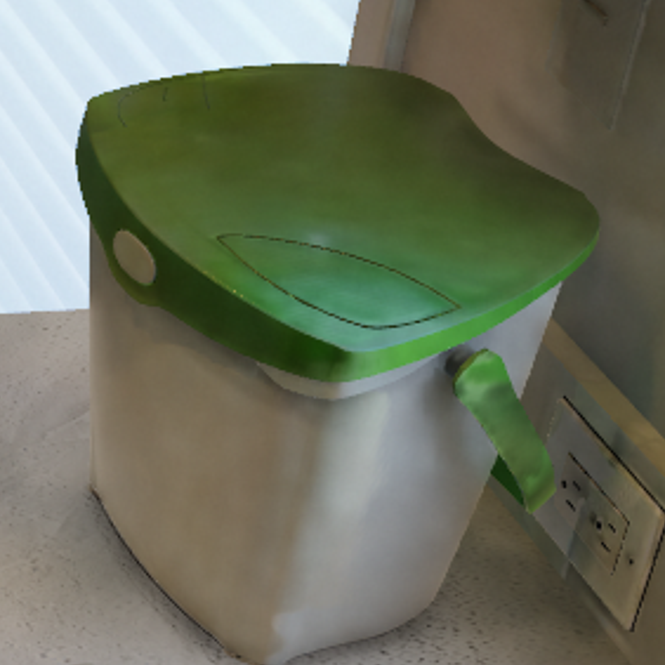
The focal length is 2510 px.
What distance is the white bin @ (350,425) from the camera at?
117.2 centimetres
Test: the white bin @ (350,425) width greater than 51 centimetres? Answer yes or no.
No
